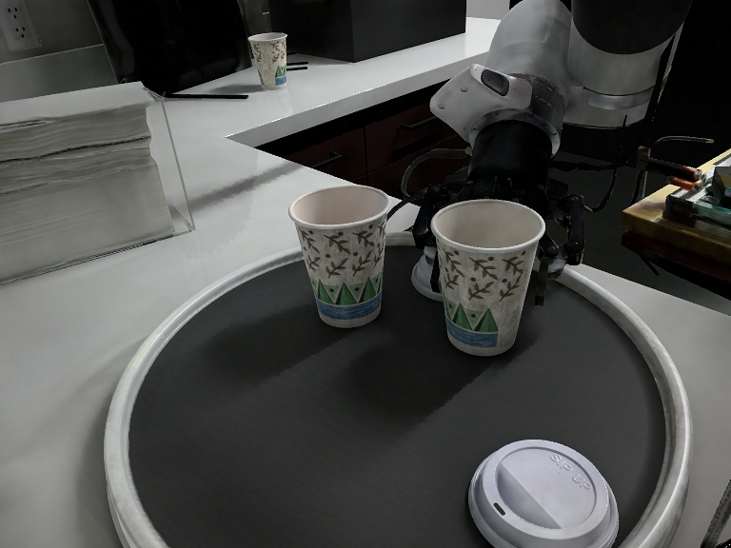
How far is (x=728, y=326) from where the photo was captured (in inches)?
21.52

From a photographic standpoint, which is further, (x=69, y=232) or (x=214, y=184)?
(x=214, y=184)

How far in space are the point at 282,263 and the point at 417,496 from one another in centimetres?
33.0

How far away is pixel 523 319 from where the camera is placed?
543mm

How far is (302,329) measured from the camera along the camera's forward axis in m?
0.551

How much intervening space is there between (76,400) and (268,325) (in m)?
0.179

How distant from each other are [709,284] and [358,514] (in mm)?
704

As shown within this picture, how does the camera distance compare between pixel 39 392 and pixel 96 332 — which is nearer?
pixel 39 392

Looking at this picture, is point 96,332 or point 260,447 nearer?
point 260,447

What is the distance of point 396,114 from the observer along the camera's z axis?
146.8 cm

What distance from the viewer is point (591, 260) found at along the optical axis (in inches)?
89.78

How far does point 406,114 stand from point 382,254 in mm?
1053

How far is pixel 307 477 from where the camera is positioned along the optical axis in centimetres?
40.7

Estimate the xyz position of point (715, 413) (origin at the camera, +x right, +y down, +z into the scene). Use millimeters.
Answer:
(274, 109, 458)

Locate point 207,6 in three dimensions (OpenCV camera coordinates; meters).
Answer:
(-0.386, -0.657, 1.435)

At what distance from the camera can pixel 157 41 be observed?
1.344 meters

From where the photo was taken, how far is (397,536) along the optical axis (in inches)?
14.34
